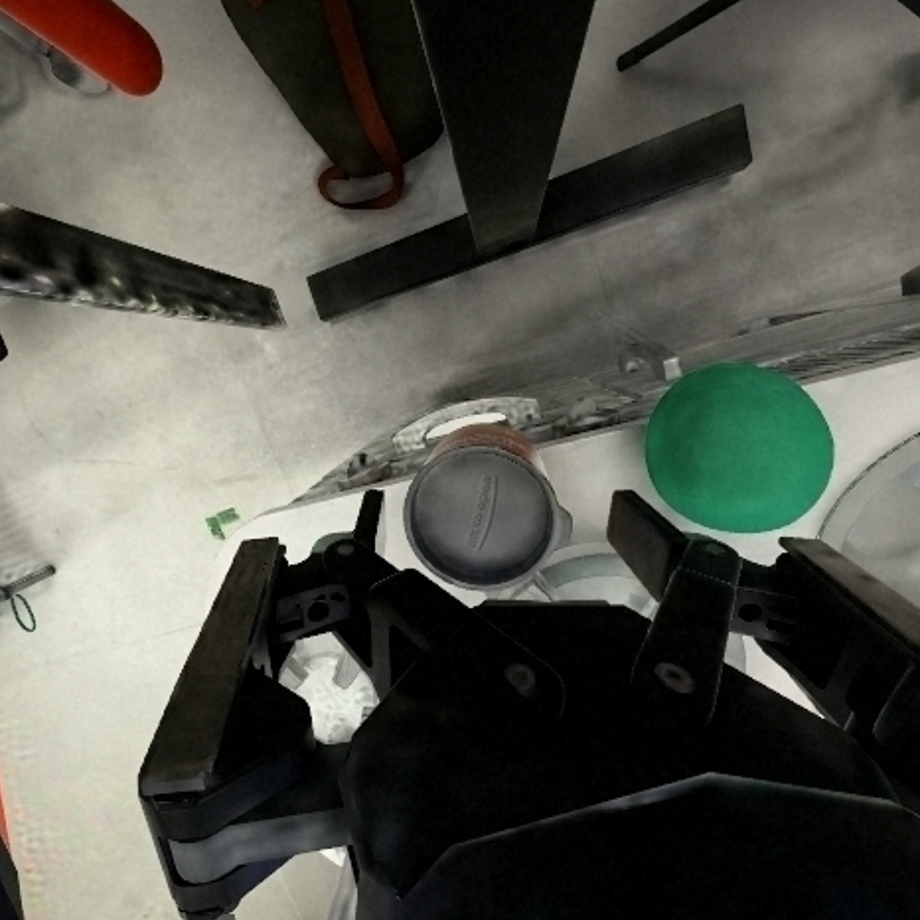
the spot at x=820, y=510 horizontal side vs hand:
right
range to the tin can at x=484, y=439 from gripper tips (centimeters):
2.5
Euclidean distance to the spot at x=496, y=14 from fingertips (centimeters):
20.7
vertical gripper jog to the spot at x=820, y=510 in wrist frame (centimeters; use signs: + is down):
2.0
distance, fingertips to the spot at x=478, y=492 (centimeters):
1.0
